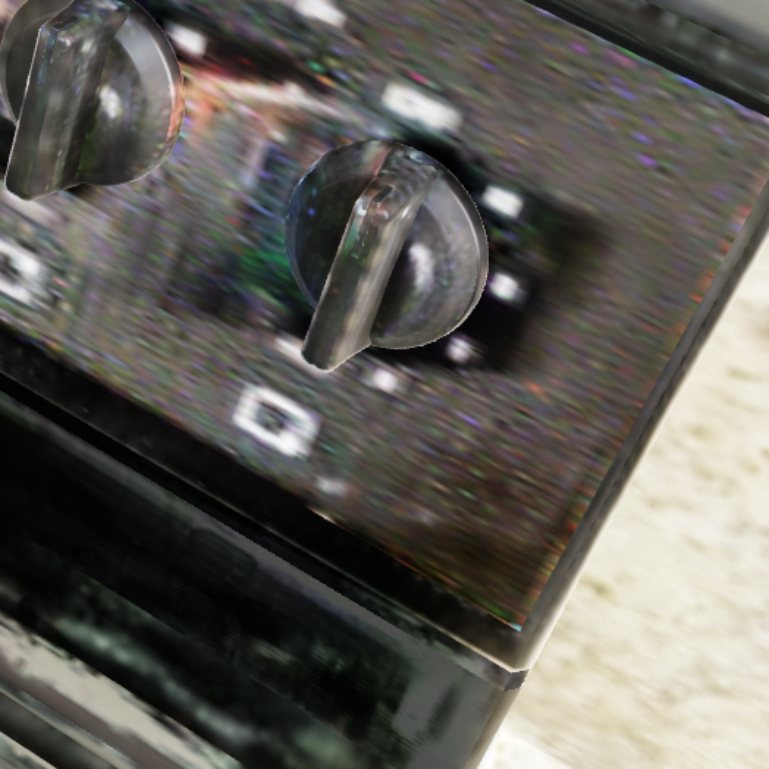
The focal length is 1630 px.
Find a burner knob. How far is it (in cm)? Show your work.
Location: (420, 273)
Endpoints: (370, 139), (401, 349)
Span in pixels = sqrt((401 - 370)**2 + (349 - 139)**2) = 212 px
Real span ~ 4.4 cm
Distance from the camera = focal length * real span / span in pixels = 1630 * 4.4 / 212 = 33.8 cm
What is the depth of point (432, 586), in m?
0.367
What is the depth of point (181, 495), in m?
0.452
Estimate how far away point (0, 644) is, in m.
0.487
